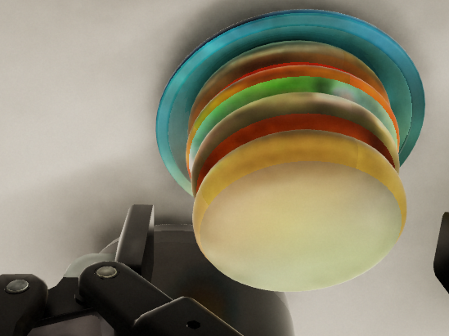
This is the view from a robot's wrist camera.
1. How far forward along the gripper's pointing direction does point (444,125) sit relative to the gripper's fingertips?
~47 millimeters
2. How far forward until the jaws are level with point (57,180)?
~61 millimeters
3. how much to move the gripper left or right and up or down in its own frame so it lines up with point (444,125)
66 millimeters right and 19 millimeters up
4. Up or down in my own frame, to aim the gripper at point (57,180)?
down
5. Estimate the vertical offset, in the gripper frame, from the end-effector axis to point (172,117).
25 millimeters up
